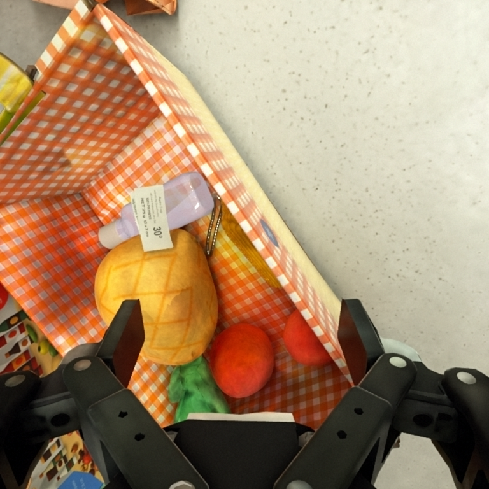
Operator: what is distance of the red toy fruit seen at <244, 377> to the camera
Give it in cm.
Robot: Close to 27.2 cm.
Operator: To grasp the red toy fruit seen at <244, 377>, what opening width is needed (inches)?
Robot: Looks like 1.9 in.
